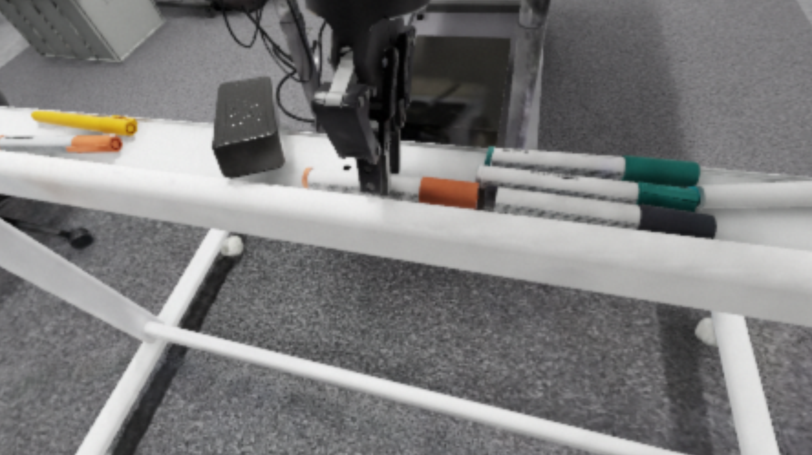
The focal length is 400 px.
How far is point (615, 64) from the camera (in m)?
1.542
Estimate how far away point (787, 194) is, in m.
0.252
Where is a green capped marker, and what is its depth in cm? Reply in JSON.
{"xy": [573, 189], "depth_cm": 27.6}
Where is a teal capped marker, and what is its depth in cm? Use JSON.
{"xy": [765, 198], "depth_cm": 25.4}
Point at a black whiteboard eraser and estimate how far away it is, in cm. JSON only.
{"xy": [255, 105], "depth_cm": 34.9}
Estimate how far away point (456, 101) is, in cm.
132.2
